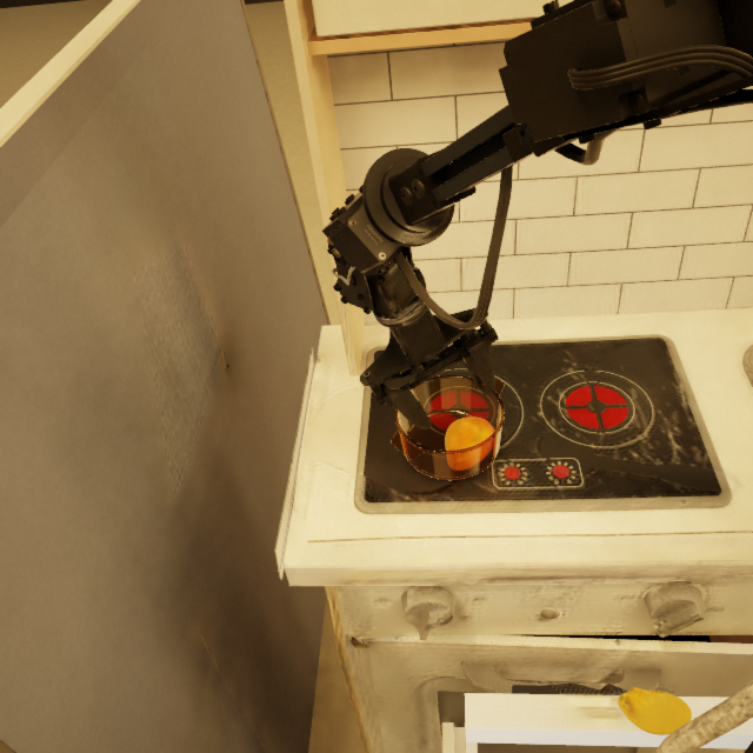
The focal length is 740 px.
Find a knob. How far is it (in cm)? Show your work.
Location: (425, 600)
Endpoints: (407, 622), (448, 590)
Size in the image = √((448 − 407)² + (622 − 590)²) = 52 px
Physical size ≈ 4.2 cm
Distance = focal length × physical size ÷ size in the image = 740 × 4.2 ÷ 52 = 59.8 cm
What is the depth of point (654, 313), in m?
0.71
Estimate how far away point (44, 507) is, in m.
0.52
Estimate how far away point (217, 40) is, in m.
0.98
